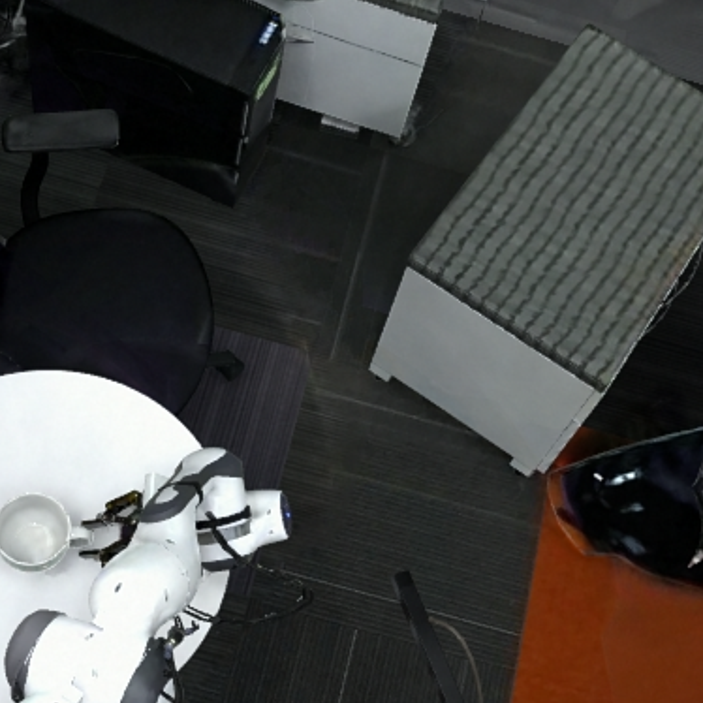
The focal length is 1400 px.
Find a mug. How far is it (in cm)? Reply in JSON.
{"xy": [36, 544], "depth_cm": 227.3}
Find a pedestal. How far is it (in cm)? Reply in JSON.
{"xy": [527, 301], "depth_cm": 280.3}
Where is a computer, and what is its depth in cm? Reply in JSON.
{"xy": [198, 85], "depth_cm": 303.9}
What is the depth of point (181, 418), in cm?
319.9
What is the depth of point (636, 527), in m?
3.182
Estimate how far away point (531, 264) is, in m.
2.842
